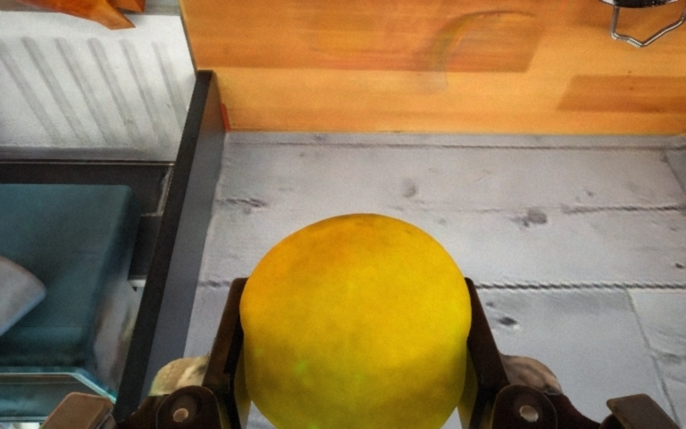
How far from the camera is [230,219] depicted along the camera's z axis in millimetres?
272

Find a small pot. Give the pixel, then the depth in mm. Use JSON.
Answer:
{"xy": [617, 3], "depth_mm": 215}

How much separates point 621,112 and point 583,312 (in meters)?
0.15

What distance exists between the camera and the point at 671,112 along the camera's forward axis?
31.0 centimetres

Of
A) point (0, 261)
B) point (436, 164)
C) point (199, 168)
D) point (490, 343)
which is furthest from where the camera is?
point (436, 164)

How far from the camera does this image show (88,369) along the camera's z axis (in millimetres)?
219

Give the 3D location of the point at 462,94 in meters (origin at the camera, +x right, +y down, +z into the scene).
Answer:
(0.077, -0.078, 0.294)

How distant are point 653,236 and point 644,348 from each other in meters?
0.08

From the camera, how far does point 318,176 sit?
294mm

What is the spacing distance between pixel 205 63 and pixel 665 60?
27.9 cm

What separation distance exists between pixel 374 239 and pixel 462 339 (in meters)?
0.03

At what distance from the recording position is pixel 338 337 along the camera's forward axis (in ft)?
0.31

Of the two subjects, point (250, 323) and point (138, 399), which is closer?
point (250, 323)

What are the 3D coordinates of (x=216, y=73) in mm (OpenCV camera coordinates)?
(-77, -86, 277)

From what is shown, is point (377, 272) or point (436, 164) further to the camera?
point (436, 164)

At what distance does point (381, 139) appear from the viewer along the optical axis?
31.6cm

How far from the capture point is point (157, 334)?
0.19 meters

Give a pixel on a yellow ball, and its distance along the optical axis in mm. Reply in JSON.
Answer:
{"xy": [346, 292], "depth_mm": 97}

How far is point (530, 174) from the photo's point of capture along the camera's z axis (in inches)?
11.85
